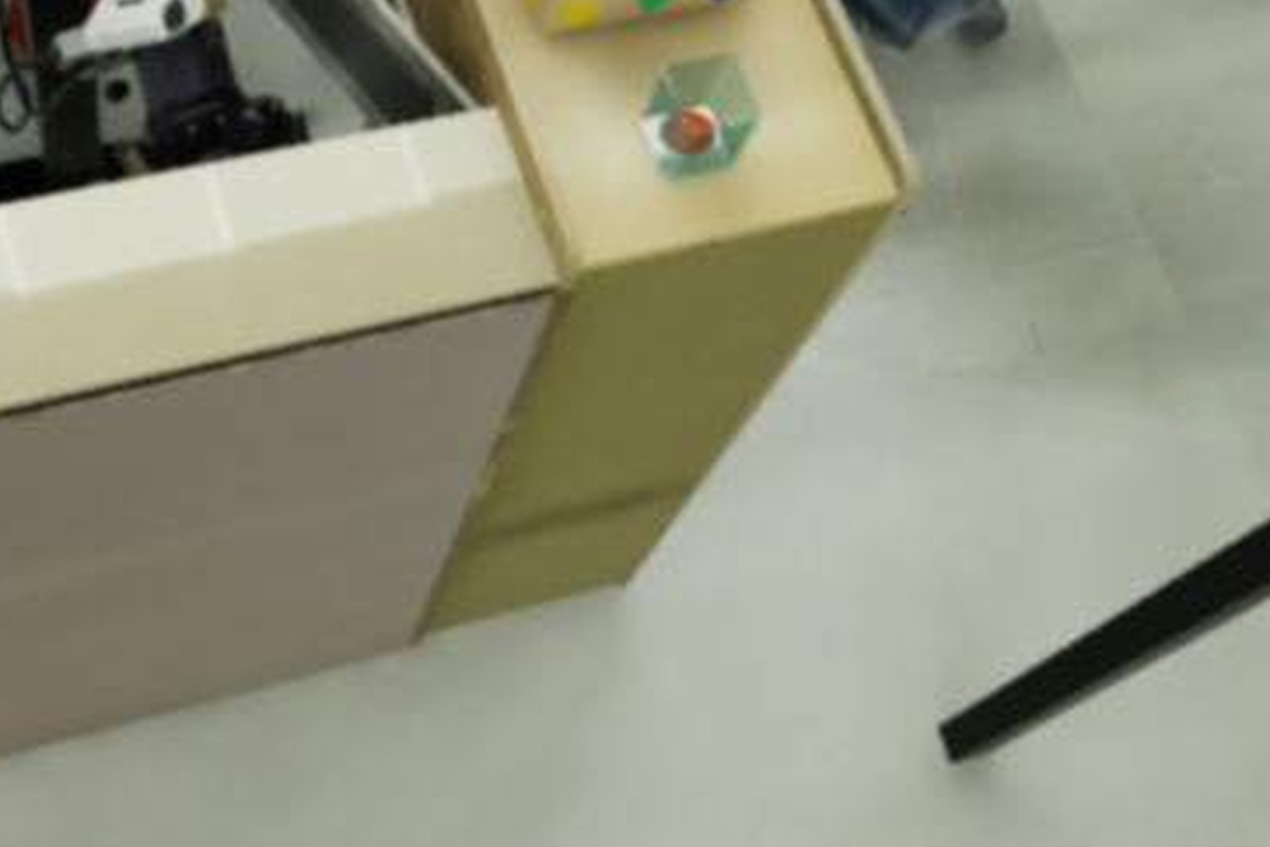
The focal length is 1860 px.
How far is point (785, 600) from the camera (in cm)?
230.1
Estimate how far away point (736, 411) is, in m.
1.769
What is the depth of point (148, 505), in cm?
150.2
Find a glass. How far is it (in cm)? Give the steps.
Pixel: (676, 82)
Edges: (644, 130), (759, 101)
Size in the image = sqrt((759 - 644)**2 + (130 - 101)**2) = 119 px
True size ~ 9.0 cm
Depth = focal length * true size / size in the image = 1860 * 9.0 / 119 = 140.7 cm
